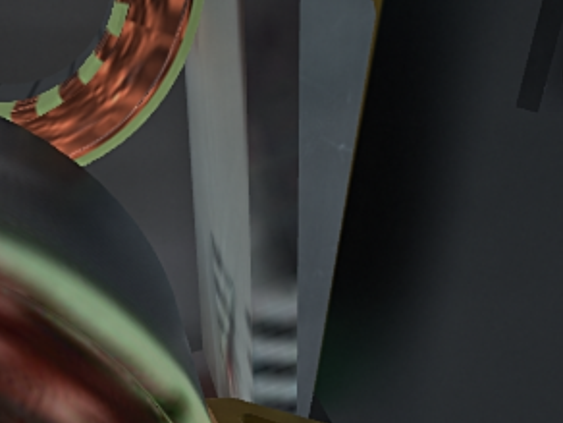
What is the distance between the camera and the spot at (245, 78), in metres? around 0.128 m
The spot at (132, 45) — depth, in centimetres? around 14.6 cm
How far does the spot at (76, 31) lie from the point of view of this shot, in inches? around 7.6 in
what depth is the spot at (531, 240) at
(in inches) around 47.3 in
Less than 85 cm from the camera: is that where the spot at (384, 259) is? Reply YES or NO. NO
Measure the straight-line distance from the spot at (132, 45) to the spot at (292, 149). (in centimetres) around 4.8 cm
